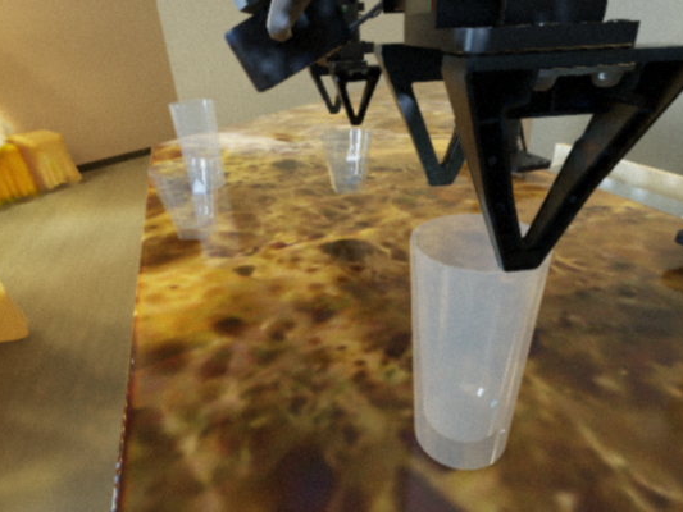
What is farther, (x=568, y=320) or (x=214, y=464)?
(x=568, y=320)

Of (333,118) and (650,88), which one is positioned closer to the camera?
(650,88)

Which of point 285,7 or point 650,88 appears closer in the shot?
point 285,7

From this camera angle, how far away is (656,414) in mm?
273

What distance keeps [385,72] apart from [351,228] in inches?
13.35

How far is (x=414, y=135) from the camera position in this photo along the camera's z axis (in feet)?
0.765

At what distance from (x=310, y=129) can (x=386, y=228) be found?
651 millimetres

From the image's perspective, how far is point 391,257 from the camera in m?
0.482

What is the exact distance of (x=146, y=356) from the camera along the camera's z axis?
0.357m

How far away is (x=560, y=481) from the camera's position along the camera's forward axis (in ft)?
0.779

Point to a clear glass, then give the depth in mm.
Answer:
(346,152), 629 mm

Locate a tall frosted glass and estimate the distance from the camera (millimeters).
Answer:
(491, 337), 196 millimeters

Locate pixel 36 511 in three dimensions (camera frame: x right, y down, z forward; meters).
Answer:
(-0.896, 0.752, 1.322)

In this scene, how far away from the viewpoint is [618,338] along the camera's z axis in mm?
340

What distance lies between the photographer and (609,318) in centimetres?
36.4

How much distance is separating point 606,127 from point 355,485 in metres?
0.217

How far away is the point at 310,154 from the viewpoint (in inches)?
35.54

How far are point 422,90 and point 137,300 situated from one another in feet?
5.074

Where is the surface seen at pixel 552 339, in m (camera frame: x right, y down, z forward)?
(0.171, 0.068, 0.344)
